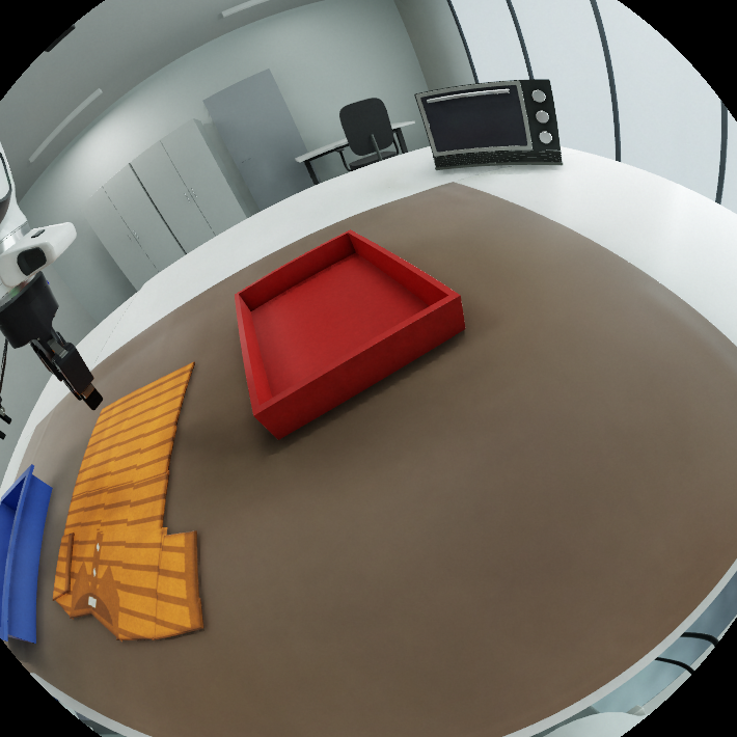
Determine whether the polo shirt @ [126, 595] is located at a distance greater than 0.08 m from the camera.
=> Yes
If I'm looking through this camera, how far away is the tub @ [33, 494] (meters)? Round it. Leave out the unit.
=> 0.31
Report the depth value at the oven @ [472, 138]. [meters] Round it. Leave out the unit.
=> 0.62
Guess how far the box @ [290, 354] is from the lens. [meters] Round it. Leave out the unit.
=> 0.36
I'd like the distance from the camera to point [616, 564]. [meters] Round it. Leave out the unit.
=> 0.12
